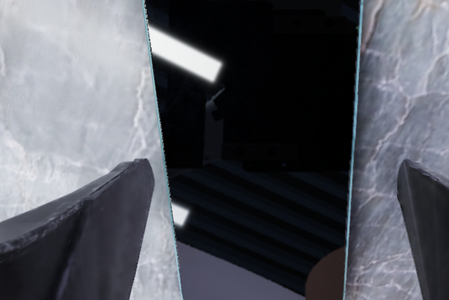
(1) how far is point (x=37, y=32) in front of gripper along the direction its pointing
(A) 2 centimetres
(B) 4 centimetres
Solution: (B)
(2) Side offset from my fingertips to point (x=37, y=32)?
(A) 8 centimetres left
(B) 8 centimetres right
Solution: (A)
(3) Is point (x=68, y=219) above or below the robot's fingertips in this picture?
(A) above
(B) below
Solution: (B)
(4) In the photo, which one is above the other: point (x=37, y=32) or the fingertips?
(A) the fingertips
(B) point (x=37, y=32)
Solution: (B)
